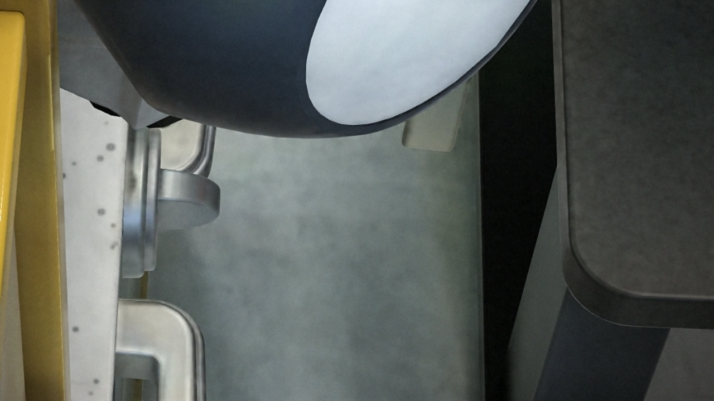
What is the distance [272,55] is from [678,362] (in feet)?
3.427

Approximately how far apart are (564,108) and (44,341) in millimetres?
314

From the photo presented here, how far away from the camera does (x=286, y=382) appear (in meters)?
1.453

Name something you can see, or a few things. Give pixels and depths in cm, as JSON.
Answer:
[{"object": "oven knob", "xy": [181, 199], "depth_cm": 88.5}]

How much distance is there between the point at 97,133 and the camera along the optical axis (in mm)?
853

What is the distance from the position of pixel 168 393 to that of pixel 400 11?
0.506 meters

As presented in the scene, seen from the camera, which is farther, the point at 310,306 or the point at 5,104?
the point at 310,306

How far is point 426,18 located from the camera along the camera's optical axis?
46.5 cm

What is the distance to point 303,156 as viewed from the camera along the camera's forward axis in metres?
1.532

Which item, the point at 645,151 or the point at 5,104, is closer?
the point at 5,104

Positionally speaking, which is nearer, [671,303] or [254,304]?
[671,303]

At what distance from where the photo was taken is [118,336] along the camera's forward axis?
960 millimetres

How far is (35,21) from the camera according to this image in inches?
13.33

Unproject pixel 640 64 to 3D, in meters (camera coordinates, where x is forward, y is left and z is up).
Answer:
(0.711, -0.076, 0.037)

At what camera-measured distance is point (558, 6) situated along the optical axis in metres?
0.724

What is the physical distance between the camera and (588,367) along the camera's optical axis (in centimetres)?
126.5

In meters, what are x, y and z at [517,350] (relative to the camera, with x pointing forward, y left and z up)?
(1.362, -0.083, -0.077)

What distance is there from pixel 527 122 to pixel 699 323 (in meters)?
0.833
